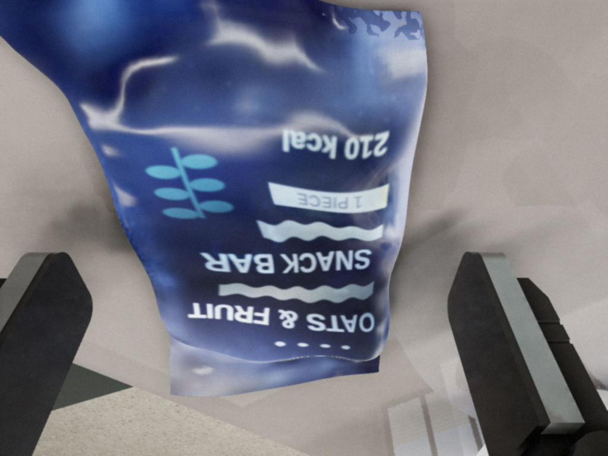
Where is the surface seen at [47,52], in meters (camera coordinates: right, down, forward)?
(-0.039, -0.027, 0.065)

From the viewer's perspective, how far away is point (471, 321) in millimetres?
88

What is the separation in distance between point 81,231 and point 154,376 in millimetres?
75

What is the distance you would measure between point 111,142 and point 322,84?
38mm

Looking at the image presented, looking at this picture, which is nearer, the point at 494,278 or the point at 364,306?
the point at 494,278

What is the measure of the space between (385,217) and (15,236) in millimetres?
94

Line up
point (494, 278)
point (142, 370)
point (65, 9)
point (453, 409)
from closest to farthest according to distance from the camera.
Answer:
point (65, 9) → point (494, 278) → point (142, 370) → point (453, 409)

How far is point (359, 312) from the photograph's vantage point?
0.110 m

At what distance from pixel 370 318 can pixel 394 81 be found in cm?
6.2

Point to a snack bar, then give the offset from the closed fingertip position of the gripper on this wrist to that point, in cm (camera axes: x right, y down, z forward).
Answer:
(291, 167), offset (0.6, -1.8, -2.4)

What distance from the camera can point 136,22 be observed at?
0.066m

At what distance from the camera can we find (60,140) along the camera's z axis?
91 mm

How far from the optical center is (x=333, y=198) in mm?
83

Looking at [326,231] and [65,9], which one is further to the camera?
[326,231]

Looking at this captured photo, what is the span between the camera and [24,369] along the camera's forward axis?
78 millimetres

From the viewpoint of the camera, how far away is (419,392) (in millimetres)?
171

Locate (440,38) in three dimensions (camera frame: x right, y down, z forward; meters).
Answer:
(0.025, -0.034, 0.078)

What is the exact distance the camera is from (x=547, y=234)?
0.366 feet
